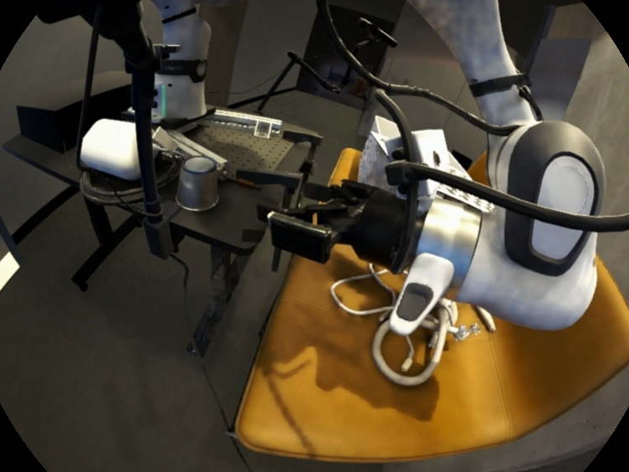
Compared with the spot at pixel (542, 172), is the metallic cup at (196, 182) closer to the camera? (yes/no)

no

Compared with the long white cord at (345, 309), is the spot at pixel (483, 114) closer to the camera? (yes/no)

yes

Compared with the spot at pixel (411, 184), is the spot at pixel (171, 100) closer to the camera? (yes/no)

no

